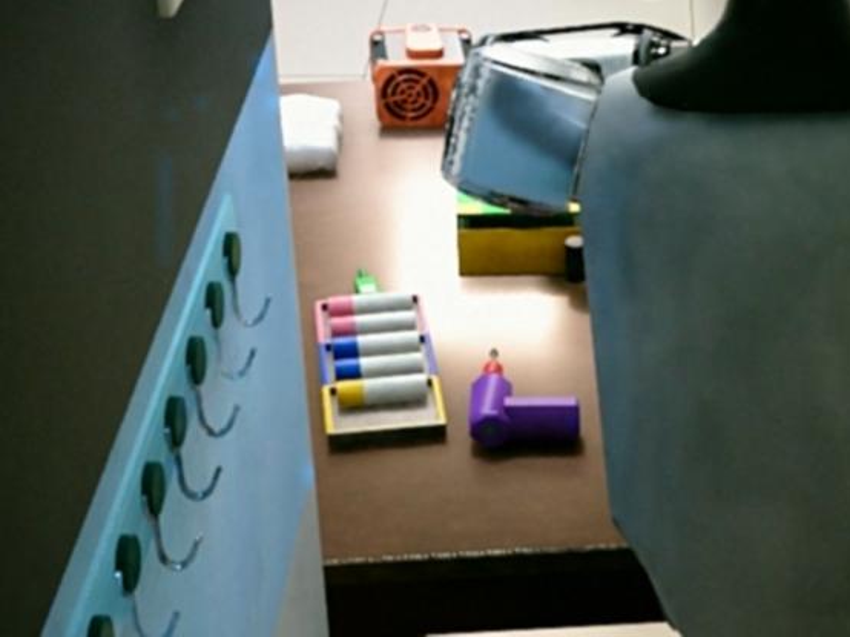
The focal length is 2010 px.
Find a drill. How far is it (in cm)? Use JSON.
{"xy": [528, 422], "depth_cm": 133.1}
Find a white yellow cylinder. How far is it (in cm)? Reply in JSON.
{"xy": [388, 386], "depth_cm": 137.5}
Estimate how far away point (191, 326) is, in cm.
81.6
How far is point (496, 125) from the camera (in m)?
1.012
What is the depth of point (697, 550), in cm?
101.1
